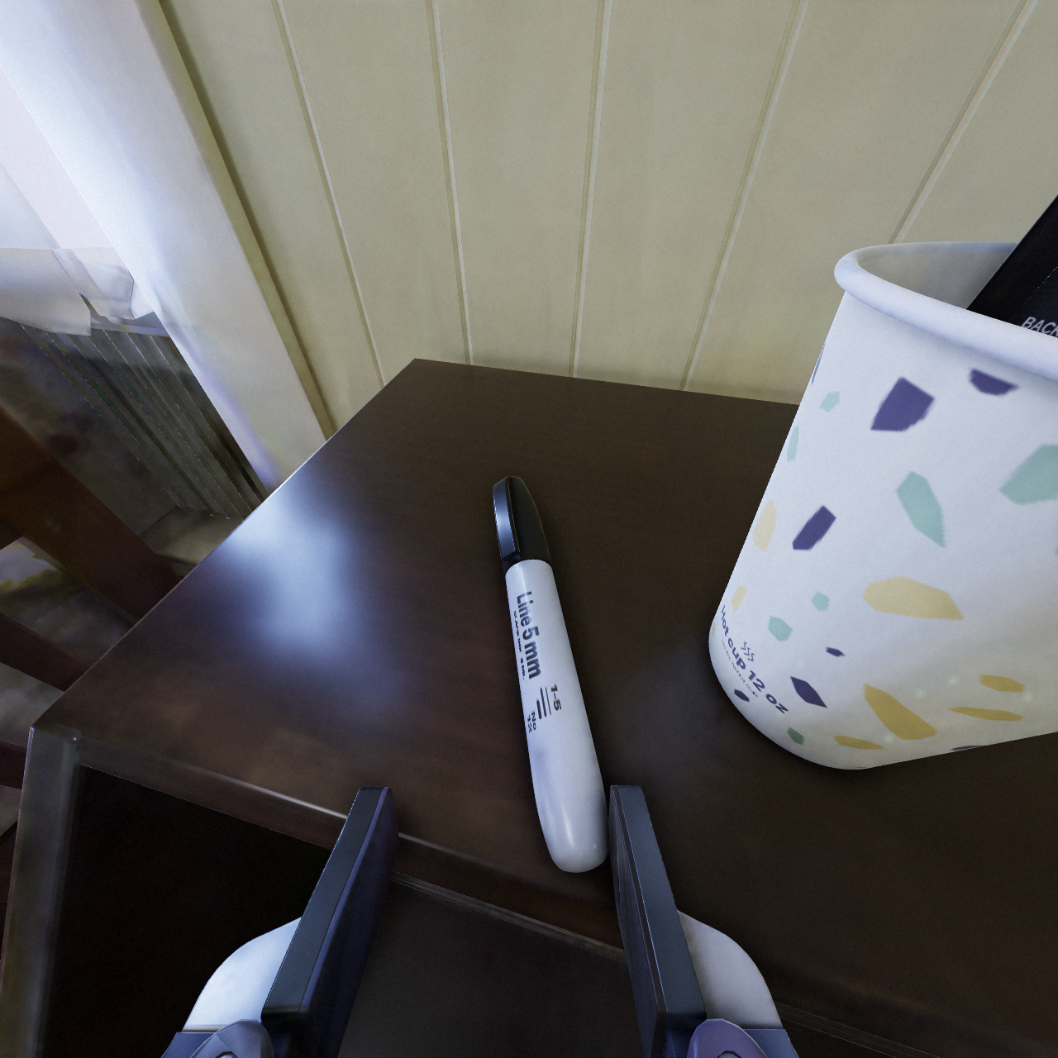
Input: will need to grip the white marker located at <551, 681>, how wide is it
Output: 1.7 cm
